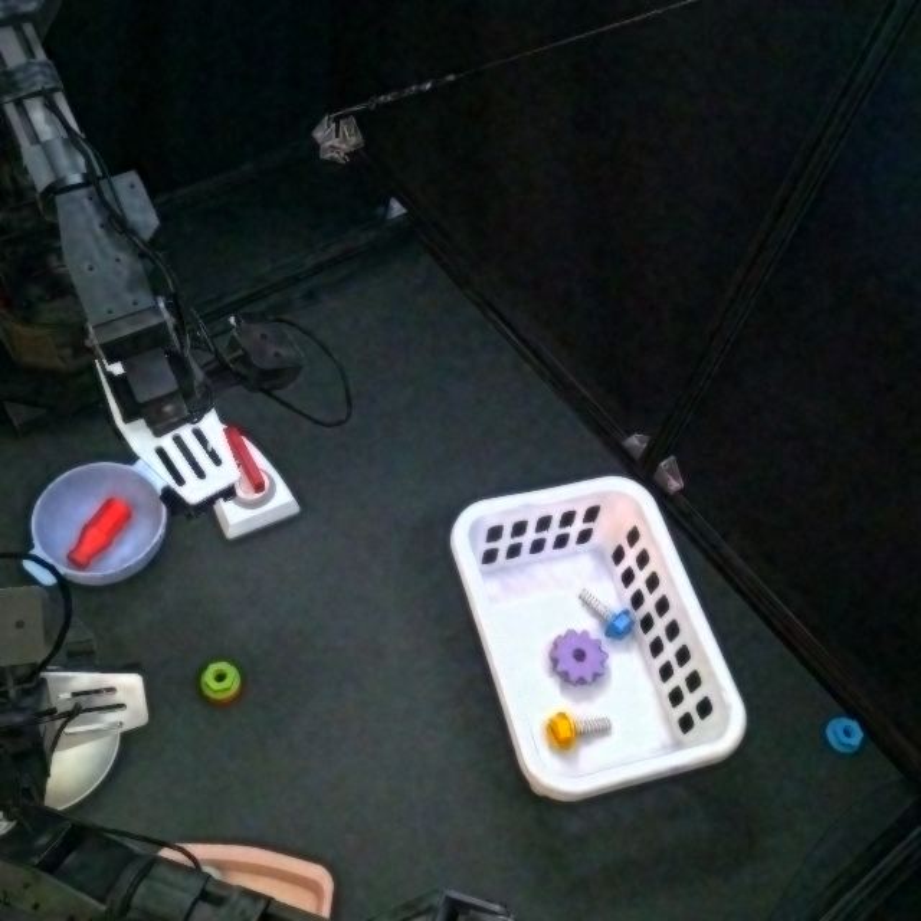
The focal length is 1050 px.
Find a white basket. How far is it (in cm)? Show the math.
Pixel: (533, 618)
Edges: (554, 487), (646, 781)
Size in pixels = √((646 − 554)² + (781 − 487)²) = 308 px
True size ≈ 27.5 cm
Depth = focal length × true size / size in pixels = 1050 × 27.5 / 308 = 93.8 cm
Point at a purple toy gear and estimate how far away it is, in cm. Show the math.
Pixel: (567, 643)
Edges: (554, 641), (601, 673)
Size in pixels = √((601 − 554)² + (673 − 641)²) = 57 px
True size ≈ 5.3 cm
Depth = focal length × true size / size in pixels = 1050 × 5.3 / 57 = 97.6 cm
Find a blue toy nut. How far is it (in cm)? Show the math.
Pixel: (833, 731)
Edges: (826, 735), (863, 735)
Size in pixels = 863 − 826 = 37 px
True size ≈ 3.4 cm
Depth = focal length × true size / size in pixels = 1050 × 3.4 / 37 = 96.5 cm
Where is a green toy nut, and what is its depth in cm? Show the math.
Pixel: (207, 679)
Edges: (201, 680), (240, 680)
Size in pixels = 240 − 201 = 39 px
True size ≈ 3.5 cm
Depth = focal length × true size / size in pixels = 1050 × 3.5 / 39 = 94.2 cm
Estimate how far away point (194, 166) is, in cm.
125.8
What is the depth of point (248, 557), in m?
1.031
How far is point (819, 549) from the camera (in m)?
0.987
